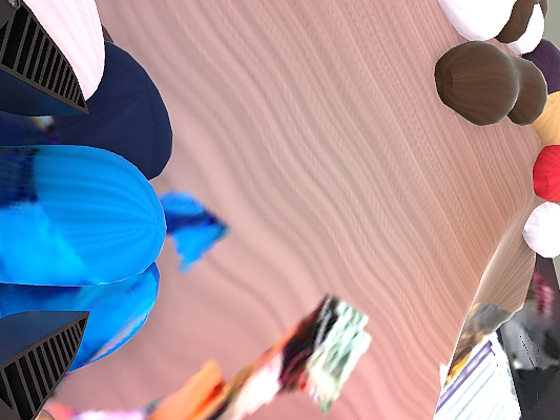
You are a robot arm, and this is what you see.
Prompt: Which has the larger distance to the camera, the point at (x=555, y=320) or the point at (x=46, y=125)?
Response: The point at (x=555, y=320)

Prompt: In this picture, how far from the camera is the point at (x=135, y=149)? [centimetres]
Response: Around 19.9 cm

Prompt: Please compute the straight-line distance between the point at (x=135, y=149) and the point at (x=89, y=202). [centimetres]
Response: Around 3.4 cm

Prompt: Tell me the distance from the viewpoint to the point at (x=27, y=299). [centimetres]
Response: Around 19.2 cm

Prompt: What distance is the point at (x=89, y=202) from the camera at? [centimetres]
Response: Around 17.8 cm

Prompt: Is the point at (x=49, y=124) set back farther from the camera than the point at (x=475, y=387)? Answer yes or no.
Response: No

